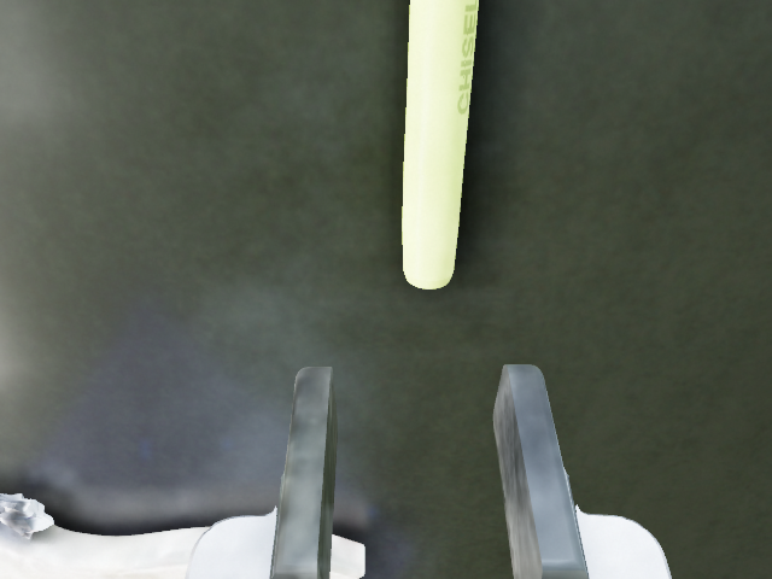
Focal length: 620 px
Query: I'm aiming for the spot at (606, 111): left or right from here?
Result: Right, judging by the image.
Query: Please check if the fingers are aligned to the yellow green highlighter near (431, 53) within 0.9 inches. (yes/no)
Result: no
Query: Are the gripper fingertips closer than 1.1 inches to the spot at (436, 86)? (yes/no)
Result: no
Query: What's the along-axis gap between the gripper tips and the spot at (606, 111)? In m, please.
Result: Roughly 0.061 metres ahead of the tips.
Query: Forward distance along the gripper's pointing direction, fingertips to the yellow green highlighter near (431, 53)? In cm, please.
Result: Estimated 5.2 centimetres.
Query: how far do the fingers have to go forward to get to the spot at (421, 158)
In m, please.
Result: Still 0.047 metres.
